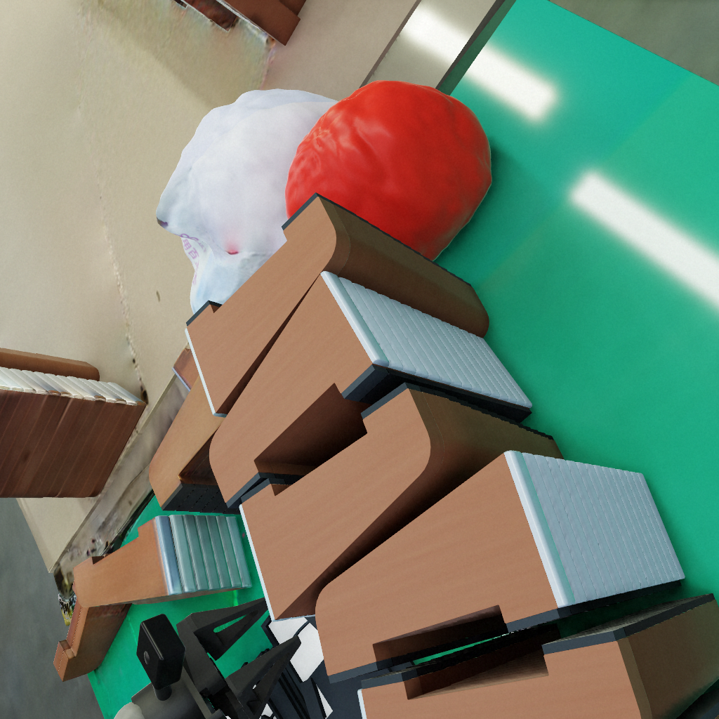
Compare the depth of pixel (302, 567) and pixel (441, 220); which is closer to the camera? pixel (302, 567)
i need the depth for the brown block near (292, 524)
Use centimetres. 45.4
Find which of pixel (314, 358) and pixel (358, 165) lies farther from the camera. pixel (358, 165)
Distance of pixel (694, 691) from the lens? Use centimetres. 39.1
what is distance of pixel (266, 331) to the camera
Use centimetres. 50.0
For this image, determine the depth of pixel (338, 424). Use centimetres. 50.0
